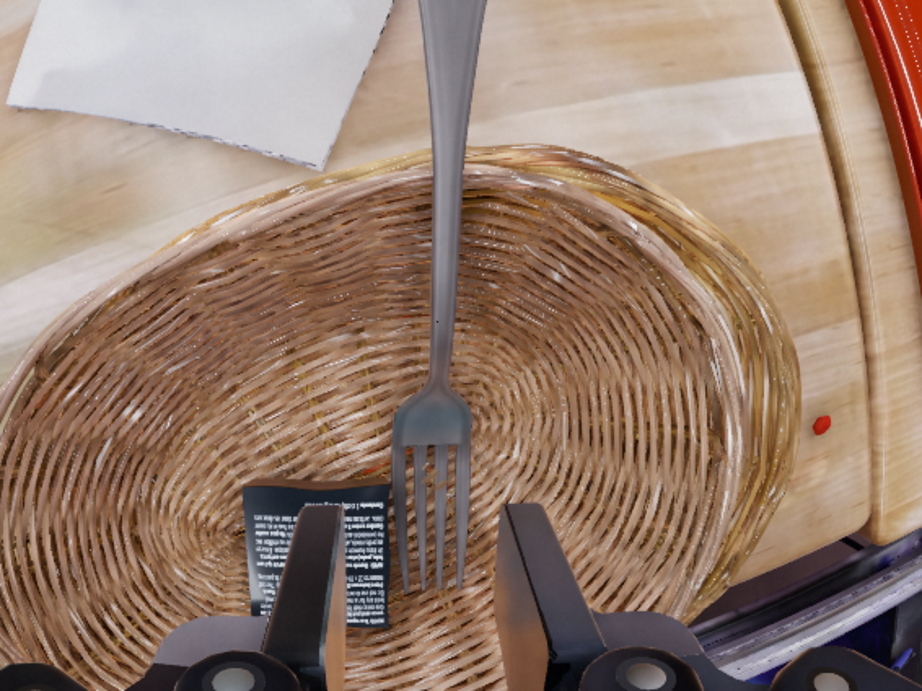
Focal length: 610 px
To center the gripper on the wicker basket at pixel (781, 448), go left or right?
right
Gripper-to-spot at (0, 545) alignment offset, please. [inches] A rough figure will do.
5 inches to the left, 1 inch down
Estimate how much forward motion is left before the fingertips draw level with the brown basket at pixel (199, 519). [inches] A rough figure will do.
4 inches
how much distance between gripper fingers and the spot at (377, 502)
[inches] A rough figure will do.
3 inches
How far to go forward till I'm level with the wicker basket at pixel (781, 448), in inches? A rough figure will do.
2 inches
